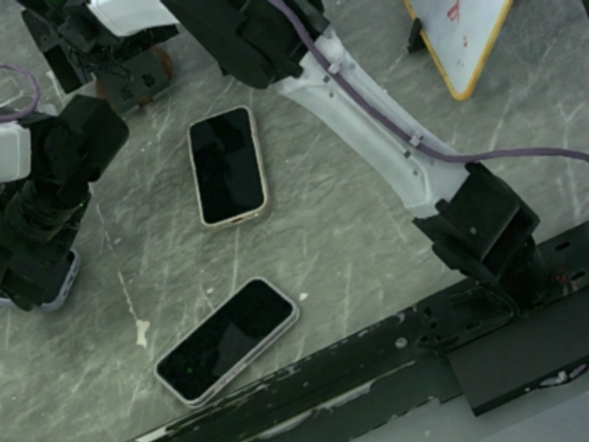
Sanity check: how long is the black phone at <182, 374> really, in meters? 0.15 metres
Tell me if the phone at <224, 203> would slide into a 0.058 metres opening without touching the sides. no
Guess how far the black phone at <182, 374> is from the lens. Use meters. 2.22 metres
